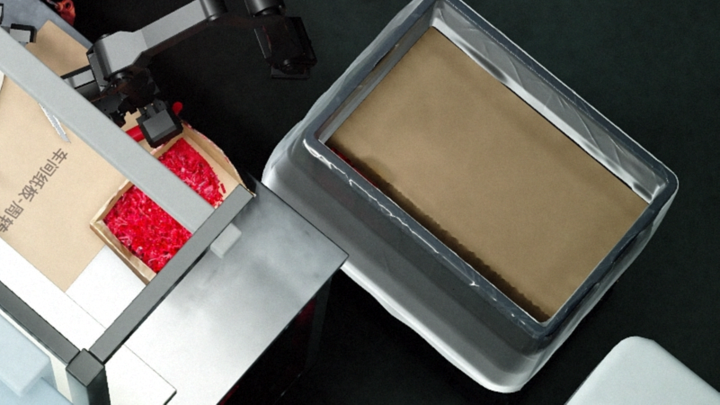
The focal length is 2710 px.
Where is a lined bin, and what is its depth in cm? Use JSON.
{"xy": [455, 327], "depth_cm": 461.9}
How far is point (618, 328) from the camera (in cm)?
528.9
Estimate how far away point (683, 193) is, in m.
5.372
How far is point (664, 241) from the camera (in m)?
5.343
